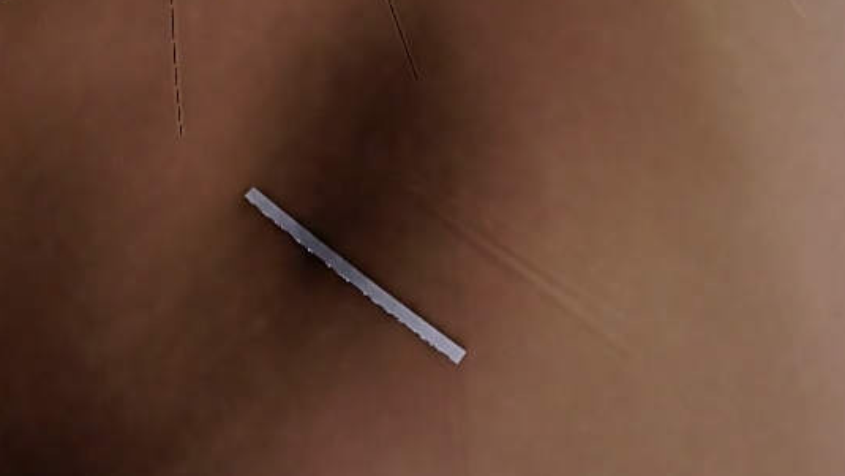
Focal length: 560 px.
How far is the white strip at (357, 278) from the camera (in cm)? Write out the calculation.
True span: about 12.1 cm
Edge pixels: (247, 193), (460, 358)
Span in the image = sqrt((460 - 247)^2 + (358 - 193)^2) = 269 px
Distance = focal length * true span / span in the image = 560 * 12.1 / 269 = 25.2 cm
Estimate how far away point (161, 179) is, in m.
0.244
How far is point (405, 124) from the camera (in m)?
0.272
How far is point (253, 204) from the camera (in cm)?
24.6
